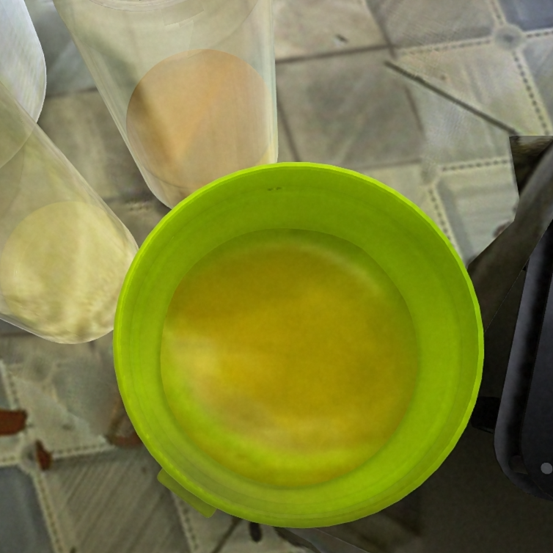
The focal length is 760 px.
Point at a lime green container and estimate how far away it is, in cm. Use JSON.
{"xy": [303, 301], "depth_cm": 31.8}
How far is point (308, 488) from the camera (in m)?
0.300
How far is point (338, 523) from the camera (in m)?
0.239
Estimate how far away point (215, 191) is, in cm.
27.2
